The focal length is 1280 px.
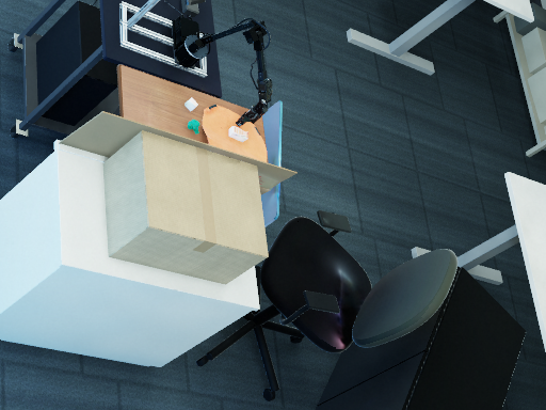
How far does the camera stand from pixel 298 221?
5266 mm

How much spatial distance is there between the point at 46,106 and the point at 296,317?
126.9cm

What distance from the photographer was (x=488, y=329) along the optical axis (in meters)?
5.399

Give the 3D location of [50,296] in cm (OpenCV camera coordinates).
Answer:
(-76.0, 31.2, 436.0)

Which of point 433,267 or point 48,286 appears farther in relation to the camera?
point 433,267

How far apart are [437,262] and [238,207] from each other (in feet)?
3.207

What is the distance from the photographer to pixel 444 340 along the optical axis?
16.968 feet

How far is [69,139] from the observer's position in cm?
434.3

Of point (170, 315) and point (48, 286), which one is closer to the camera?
point (48, 286)

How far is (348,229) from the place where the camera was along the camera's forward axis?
5074mm

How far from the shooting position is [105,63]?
497.6 cm

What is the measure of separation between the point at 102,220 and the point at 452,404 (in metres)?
1.630

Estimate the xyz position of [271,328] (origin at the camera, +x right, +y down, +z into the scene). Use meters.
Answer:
(-0.007, 0.526, 5.449)

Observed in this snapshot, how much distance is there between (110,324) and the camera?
4.619 meters

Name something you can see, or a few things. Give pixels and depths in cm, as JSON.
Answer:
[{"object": "large cardboard box", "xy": [182, 202], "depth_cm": 427.4}]

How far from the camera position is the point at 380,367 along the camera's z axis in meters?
5.297

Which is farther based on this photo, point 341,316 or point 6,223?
point 341,316

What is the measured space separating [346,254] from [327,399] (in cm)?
66.0
